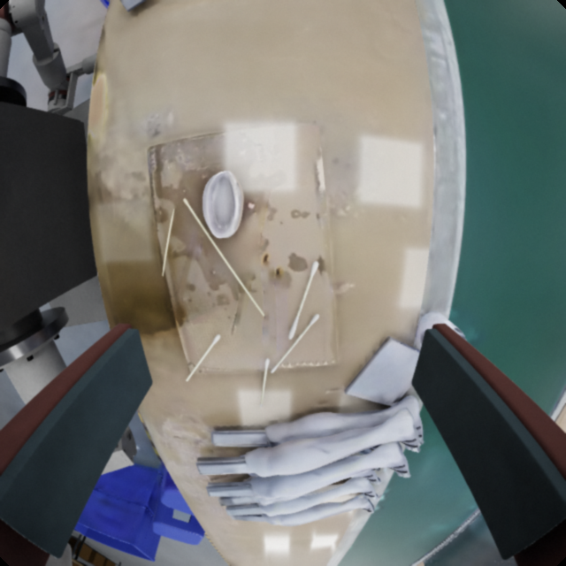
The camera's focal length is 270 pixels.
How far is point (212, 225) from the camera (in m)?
0.19
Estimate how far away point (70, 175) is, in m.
0.30
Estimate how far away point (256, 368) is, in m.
0.24
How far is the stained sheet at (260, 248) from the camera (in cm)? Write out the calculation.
Actual size ≈ 13.6 cm
Edges: (161, 259), (329, 242)
Size in the image = √((329 - 161)² + (259 - 242)²) = 169 px
Depth = focal length × actual size / size in the image = 270 × 13.6 / 169 = 21.7 cm
